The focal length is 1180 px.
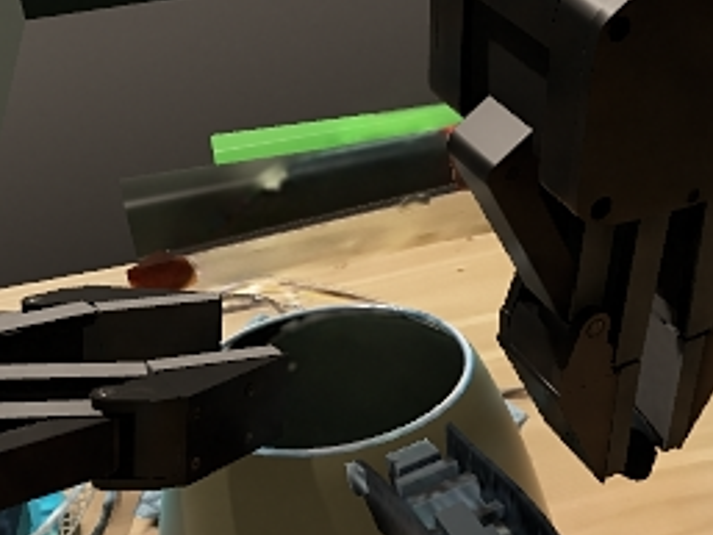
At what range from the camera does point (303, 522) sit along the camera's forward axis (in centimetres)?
32.4

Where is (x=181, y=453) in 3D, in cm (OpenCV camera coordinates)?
(-4.4, 4.8, 30.1)

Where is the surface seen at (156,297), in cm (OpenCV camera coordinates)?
(-5.9, 1.0, 35.6)

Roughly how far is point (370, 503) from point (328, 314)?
98 millimetres

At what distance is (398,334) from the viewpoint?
40.9 centimetres

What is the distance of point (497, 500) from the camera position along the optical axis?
30.9cm

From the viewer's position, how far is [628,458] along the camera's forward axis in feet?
0.94

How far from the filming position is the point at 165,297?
35.6cm

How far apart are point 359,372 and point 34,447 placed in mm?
168

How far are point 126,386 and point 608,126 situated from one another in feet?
0.49

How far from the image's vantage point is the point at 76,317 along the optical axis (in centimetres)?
33.8

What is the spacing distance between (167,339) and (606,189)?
18.1 cm

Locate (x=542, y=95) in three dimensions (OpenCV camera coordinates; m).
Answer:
(0.033, -0.030, 0.214)

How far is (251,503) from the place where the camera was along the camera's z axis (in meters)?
0.33

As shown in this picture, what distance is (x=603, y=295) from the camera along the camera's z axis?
0.829 ft

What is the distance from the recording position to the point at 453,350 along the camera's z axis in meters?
0.40
